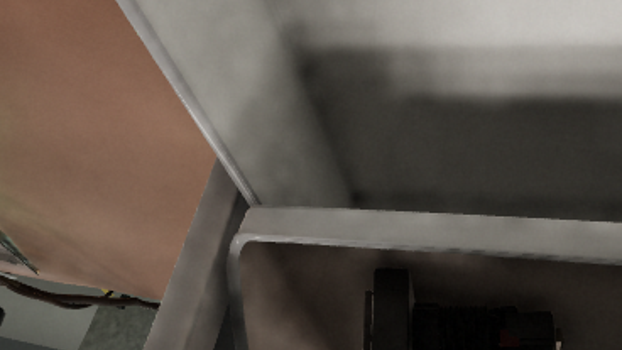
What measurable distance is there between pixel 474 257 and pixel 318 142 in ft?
0.301

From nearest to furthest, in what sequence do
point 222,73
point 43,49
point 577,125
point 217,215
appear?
point 222,73, point 217,215, point 577,125, point 43,49

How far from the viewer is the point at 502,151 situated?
0.264 m

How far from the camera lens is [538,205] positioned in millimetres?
287

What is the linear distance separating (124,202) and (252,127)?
437 mm

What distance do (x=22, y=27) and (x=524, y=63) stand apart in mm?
343

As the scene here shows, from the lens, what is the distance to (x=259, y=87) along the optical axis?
0.218m

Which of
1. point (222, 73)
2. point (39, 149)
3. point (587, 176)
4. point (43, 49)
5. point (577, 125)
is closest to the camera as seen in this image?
point (222, 73)

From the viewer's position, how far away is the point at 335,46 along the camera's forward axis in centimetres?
23.8

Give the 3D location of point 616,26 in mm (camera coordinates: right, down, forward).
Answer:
(93, -45, 201)

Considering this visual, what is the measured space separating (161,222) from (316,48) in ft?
1.408

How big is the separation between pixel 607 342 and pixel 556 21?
0.114 meters

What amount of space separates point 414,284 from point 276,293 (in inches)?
1.94

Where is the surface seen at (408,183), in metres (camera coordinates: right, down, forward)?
(0.044, 0.004, 0.300)

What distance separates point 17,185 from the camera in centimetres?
65.6

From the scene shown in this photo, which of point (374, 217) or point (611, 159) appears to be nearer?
point (374, 217)

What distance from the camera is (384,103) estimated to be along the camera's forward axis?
0.846 ft

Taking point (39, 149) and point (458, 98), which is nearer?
point (458, 98)

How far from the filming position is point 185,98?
0.180 m

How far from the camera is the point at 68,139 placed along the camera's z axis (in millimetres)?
551

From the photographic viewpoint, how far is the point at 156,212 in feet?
2.034

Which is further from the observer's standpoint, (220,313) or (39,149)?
(39,149)

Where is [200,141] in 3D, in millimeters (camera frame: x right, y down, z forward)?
(-81, -25, 496)
